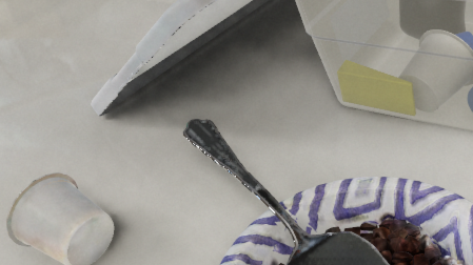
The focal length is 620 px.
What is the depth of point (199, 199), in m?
0.41
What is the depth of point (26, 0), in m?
0.77
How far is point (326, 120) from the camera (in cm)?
46.2
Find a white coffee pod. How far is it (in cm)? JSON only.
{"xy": [44, 212], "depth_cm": 36.1}
